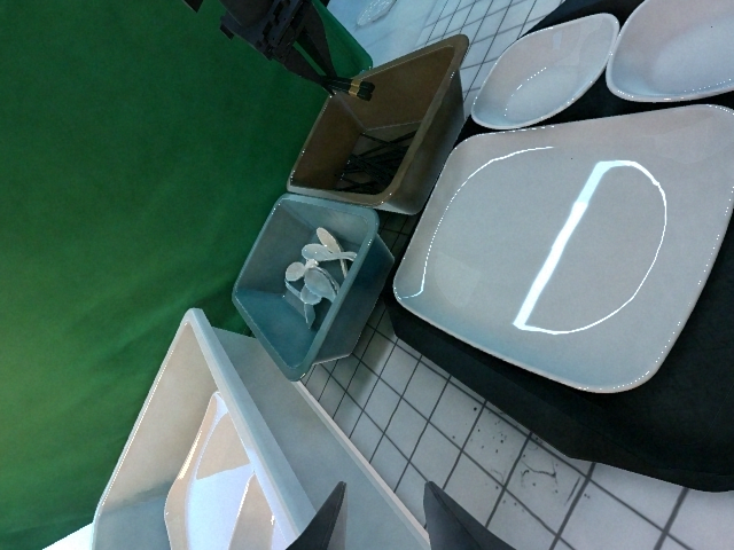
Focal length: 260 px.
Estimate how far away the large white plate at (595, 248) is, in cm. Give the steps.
Actual size ≈ 23.9 cm
Edges: (512, 364), (624, 114)
Size in the image = √((624 - 512)² + (364 - 114)²) = 274 px
Depth = focal length · actual size / size in the image = 260 · 23.9 / 274 = 22.7 cm
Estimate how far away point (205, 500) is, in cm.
40.7
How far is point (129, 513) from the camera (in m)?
0.452
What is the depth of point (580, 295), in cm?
21.5
